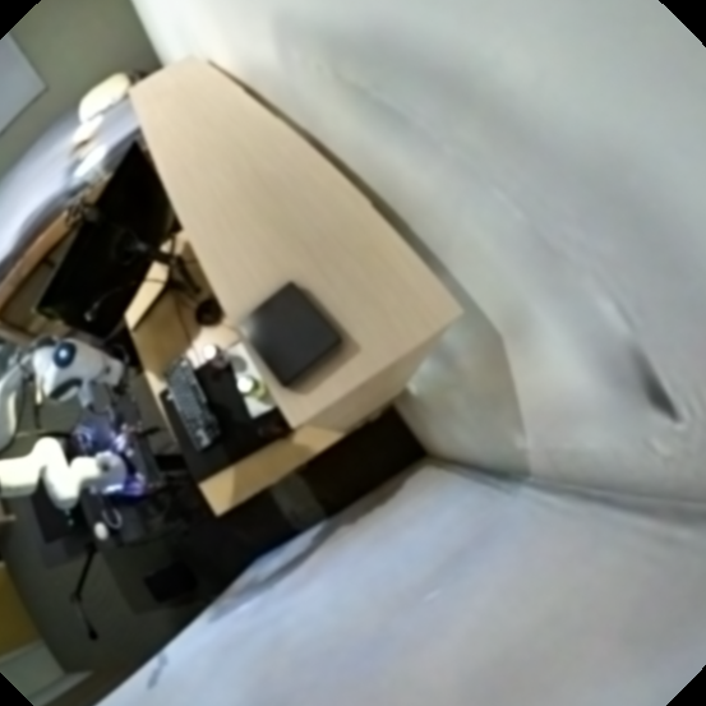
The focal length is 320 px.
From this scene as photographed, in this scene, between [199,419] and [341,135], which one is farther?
[199,419]

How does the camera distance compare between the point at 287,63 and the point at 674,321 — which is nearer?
the point at 674,321

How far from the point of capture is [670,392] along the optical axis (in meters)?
0.186

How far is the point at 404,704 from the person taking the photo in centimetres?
20.3

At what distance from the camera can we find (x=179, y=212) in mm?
451

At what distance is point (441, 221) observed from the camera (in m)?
0.386

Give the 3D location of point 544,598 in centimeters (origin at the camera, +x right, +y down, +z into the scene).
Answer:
(22.1, 28.0, 25.2)

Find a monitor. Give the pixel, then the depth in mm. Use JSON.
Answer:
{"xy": [142, 197], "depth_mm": 942}

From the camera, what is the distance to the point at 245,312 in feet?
1.302

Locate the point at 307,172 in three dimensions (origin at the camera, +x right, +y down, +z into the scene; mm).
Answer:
(-72, -285, 456)

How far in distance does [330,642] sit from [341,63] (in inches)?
35.51

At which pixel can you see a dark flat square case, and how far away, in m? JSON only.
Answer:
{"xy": [291, 322], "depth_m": 0.373}

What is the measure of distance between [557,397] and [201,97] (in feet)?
3.125

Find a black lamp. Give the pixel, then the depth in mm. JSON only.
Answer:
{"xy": [216, 309], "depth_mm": 1211}

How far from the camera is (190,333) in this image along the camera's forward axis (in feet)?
3.977

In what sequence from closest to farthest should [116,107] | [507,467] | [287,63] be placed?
[287,63] → [507,467] → [116,107]

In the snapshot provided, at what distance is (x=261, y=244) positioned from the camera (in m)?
0.423

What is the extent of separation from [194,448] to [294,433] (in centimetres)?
40.2

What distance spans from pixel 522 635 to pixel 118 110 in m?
2.760

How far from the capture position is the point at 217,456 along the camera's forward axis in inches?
42.64
